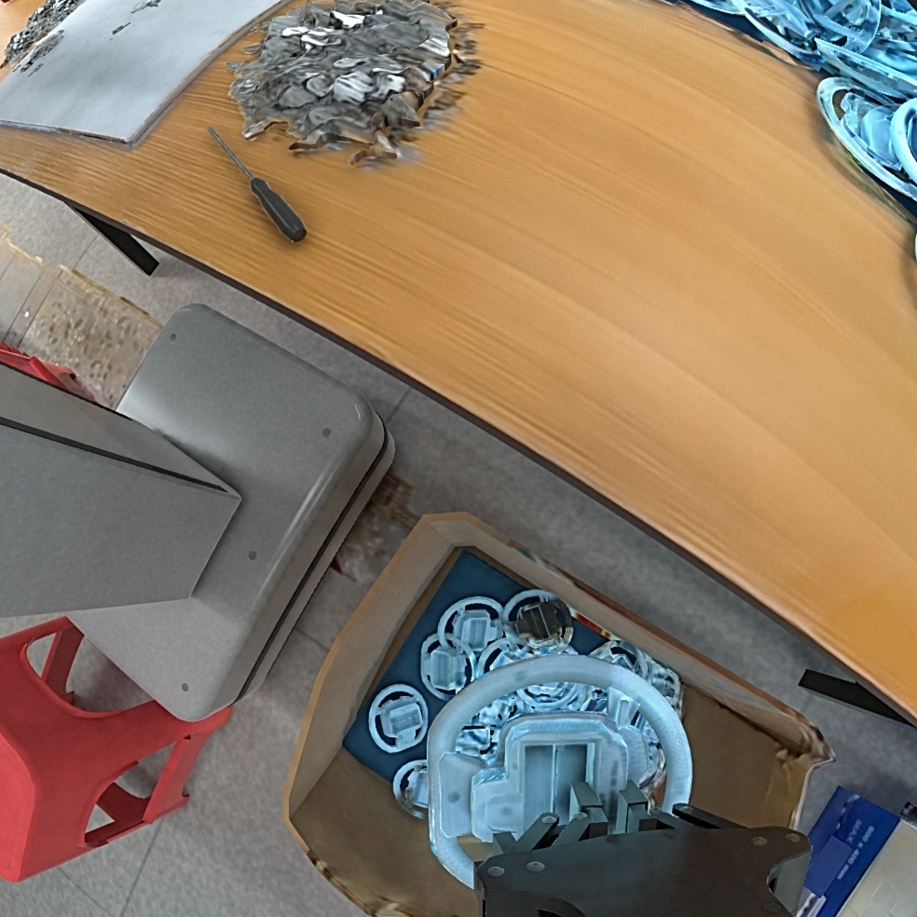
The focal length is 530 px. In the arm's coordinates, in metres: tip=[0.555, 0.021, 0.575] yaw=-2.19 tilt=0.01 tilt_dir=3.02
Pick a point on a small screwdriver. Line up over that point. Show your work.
Small screwdriver: pixel (263, 189)
Where the gripper would land: (511, 624)
Offset right in the image ≈ -0.150 m
Offset up in the image ≈ 0.260 m
Image right, in the arm's axes = (cos(yaw), sin(yaw)) = (cos(-2.19), sin(-2.19)) = (-0.580, -0.814)
Image up, in the arm's axes = (-sin(yaw), cos(yaw)) = (0.814, -0.580)
Move = offset right × image right + offset up × image up = -0.150 × (-0.580, -0.814) + 0.260 × (0.814, -0.580) = (0.299, -0.029) m
Goal = tip + move = (0.555, 0.021) + (0.299, -0.029) = (0.854, -0.008) m
Distance to move = √(0.299² + (-0.029)²) = 0.300 m
Already lined up (within 0.02 m)? 0.300 ≥ 0.02, so no
